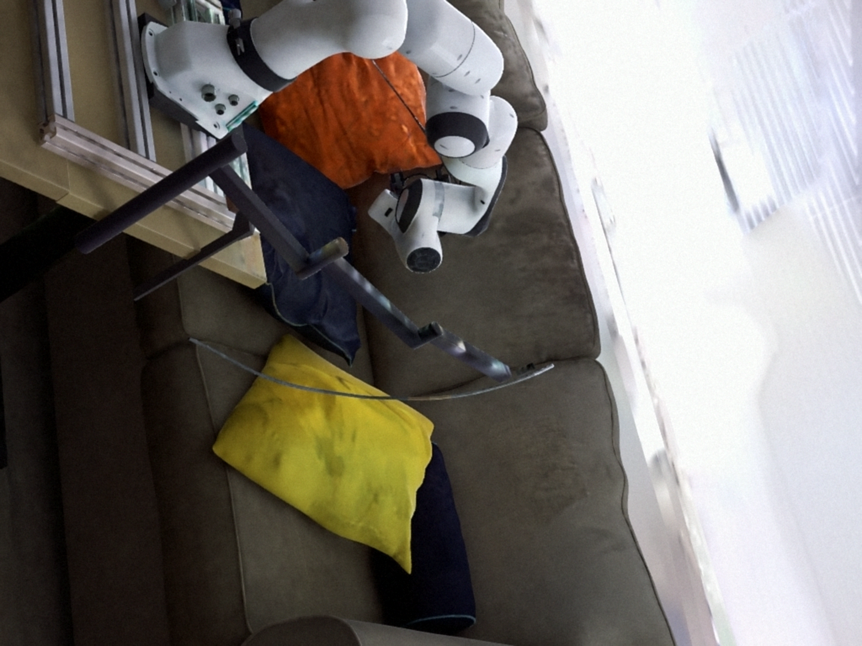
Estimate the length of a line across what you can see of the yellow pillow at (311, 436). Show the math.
Real size ≈ 37.0 cm
Edge pixels: (241, 399), (415, 493)
Apparent size = √((415 − 241)² + (493 − 399)²) = 198 px
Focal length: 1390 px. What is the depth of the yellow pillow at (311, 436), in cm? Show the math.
Depth = focal length × real size ÷ apparent size = 1390 × 37.0 ÷ 198 = 259.7 cm
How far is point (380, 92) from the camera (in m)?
3.045
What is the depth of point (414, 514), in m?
2.631
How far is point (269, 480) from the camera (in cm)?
240.6
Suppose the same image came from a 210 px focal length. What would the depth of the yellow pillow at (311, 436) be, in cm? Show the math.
Depth = focal length × real size ÷ apparent size = 210 × 37.0 ÷ 198 = 39.2 cm
